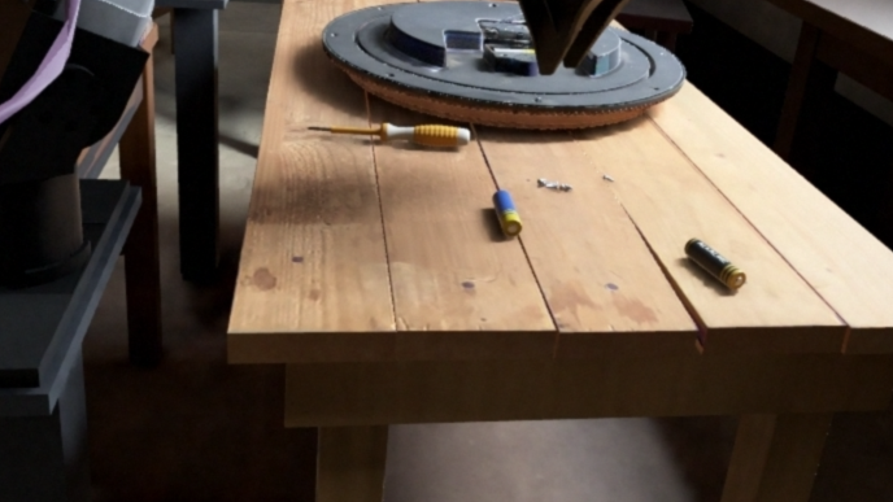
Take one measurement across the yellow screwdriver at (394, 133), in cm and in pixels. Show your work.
True size ≈ 11.9 cm
Edge pixels: (331, 132), (469, 136)
Size in pixels = sqrt((469 - 331)^2 + (136 - 132)^2) = 138 px
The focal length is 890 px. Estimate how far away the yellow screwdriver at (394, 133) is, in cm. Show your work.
Depth = focal length * true size / size in pixels = 890 * 11.9 / 138 = 76.7 cm
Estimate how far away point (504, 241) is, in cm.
62.4
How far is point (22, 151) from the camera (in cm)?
44.0
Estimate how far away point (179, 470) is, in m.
1.000
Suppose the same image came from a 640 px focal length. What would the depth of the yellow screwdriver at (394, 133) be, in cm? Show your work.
Depth = focal length * true size / size in pixels = 640 * 11.9 / 138 = 55.2 cm
